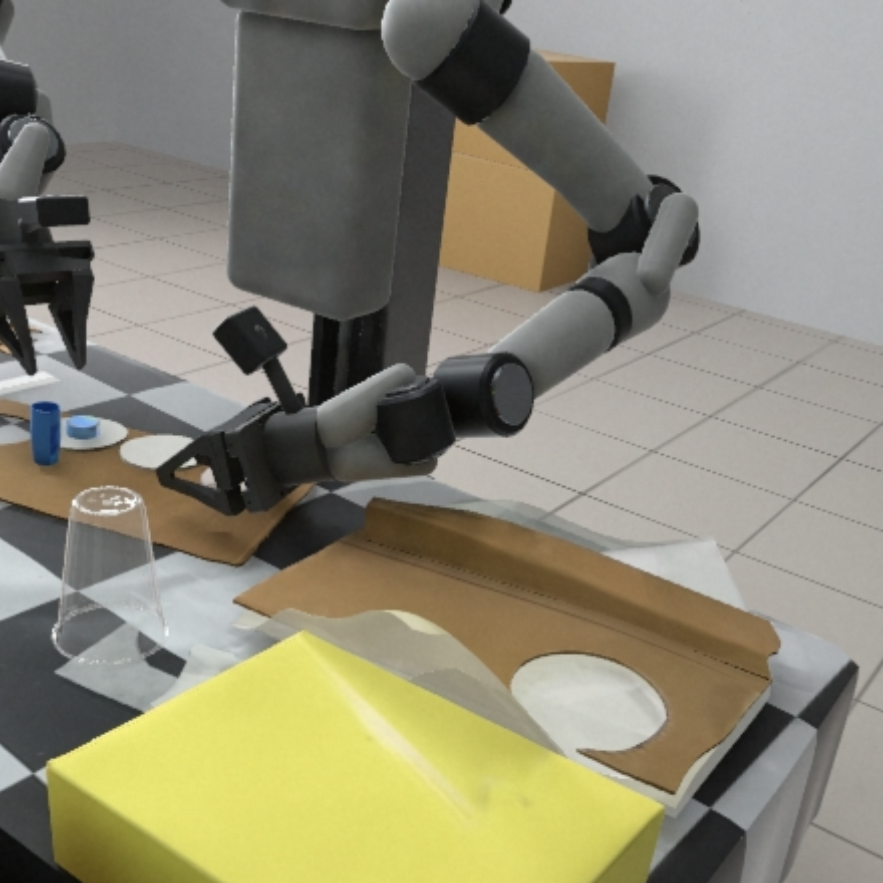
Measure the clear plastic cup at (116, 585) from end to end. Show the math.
True size: about 11.1 cm
Opposite edges: (105, 666), (130, 489)
Size in the image = sqrt((130 - 105)^2 + (666 - 489)^2) = 179 px
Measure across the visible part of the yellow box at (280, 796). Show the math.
True size: about 28.9 cm
Opposite edges: (48, 796), (644, 796)
Size in the image = 644 - 48 = 596 px
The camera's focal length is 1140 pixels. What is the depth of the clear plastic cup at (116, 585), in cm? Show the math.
Distance from the camera = focal length * true size / size in the image = 1140 * 11.1 / 179 = 70.7 cm
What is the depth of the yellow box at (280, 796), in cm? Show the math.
Distance from the camera = focal length * true size / size in the image = 1140 * 28.9 / 596 = 55.3 cm
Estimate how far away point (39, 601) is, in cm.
77.5
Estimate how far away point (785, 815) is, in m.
0.729
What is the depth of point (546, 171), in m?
0.997
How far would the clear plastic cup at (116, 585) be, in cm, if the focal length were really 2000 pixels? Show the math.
Distance from the camera = focal length * true size / size in the image = 2000 * 11.1 / 179 = 124.0 cm
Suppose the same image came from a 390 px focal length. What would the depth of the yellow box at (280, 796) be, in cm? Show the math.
Distance from the camera = focal length * true size / size in the image = 390 * 28.9 / 596 = 18.9 cm
